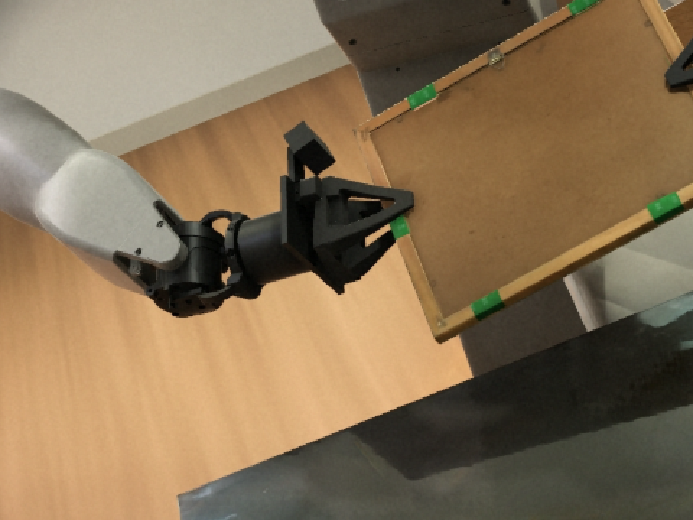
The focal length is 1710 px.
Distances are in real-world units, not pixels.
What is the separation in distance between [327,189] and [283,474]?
24.5 centimetres

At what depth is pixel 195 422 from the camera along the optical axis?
3274mm

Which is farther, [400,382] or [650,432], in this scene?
[400,382]

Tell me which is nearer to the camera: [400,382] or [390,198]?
[390,198]

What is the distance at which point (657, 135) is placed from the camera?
1.330m

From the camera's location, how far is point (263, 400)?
10.698ft

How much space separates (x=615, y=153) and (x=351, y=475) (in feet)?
1.124

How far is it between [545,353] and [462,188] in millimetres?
184

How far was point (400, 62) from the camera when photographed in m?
1.639

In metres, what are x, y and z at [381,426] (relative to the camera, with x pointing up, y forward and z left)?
(-0.143, 1.467, -0.030)

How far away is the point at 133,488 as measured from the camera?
10.280ft

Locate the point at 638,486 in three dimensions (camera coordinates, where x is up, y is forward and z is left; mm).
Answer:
(-169, 1274, -218)

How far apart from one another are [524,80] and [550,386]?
0.257m

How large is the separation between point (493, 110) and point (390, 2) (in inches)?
7.54

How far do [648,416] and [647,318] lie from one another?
0.496ft

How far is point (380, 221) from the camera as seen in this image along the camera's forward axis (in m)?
1.404

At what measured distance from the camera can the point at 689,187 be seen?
1.295 m

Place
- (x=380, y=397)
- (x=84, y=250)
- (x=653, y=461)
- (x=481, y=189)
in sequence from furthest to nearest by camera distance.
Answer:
1. (x=380, y=397)
2. (x=84, y=250)
3. (x=481, y=189)
4. (x=653, y=461)

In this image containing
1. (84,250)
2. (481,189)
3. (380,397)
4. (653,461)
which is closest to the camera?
(653,461)

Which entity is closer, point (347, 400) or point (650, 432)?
point (650, 432)

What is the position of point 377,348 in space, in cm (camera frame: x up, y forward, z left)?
(-17.1, 329.1, -6.0)

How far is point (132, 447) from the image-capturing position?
3.272 meters

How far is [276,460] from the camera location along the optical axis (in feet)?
4.844
